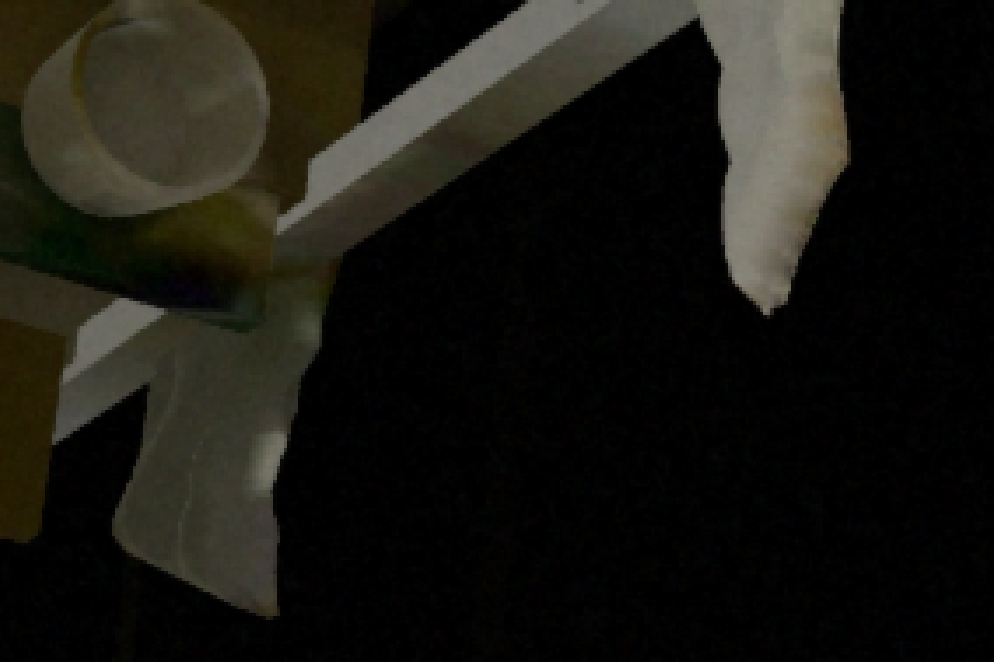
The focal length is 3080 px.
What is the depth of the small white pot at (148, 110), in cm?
134.0
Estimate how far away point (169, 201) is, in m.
1.334
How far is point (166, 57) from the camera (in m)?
1.388
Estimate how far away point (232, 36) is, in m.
1.353
